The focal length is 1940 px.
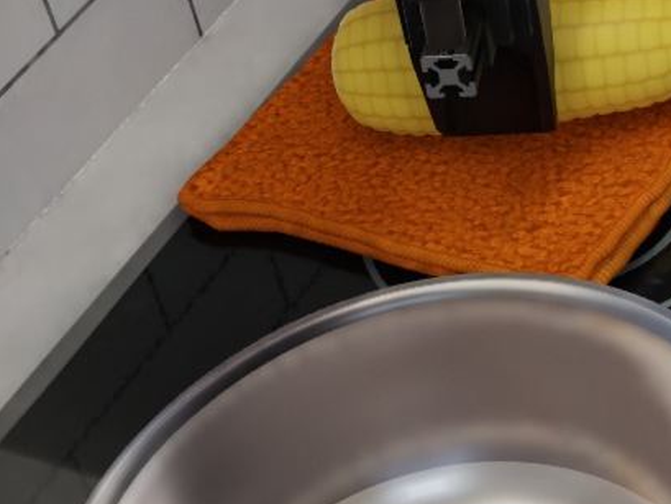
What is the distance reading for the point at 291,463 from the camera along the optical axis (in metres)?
0.36

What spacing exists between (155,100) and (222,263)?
79 mm

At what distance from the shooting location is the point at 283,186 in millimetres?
449

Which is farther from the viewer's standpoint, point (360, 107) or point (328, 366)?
point (360, 107)

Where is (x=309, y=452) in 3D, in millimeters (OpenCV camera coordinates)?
(-5, 37, 361)

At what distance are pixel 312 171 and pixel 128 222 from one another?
5.1 cm

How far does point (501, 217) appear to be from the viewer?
42.3cm

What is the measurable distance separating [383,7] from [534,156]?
0.157 feet

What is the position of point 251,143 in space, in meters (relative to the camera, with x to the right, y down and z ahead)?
(-0.020, -0.026, 0.465)

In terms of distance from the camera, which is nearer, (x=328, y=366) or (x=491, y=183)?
(x=328, y=366)

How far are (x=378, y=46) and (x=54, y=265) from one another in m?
0.10

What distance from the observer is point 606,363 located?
0.34 m

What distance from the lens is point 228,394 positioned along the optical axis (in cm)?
34.5

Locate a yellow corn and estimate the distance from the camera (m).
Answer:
(635, 58), 0.417 m

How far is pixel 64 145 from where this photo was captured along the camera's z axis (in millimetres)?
484

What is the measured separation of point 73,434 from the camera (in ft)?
1.35

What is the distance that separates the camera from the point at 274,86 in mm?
501

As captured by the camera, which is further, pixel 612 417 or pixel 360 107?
pixel 360 107
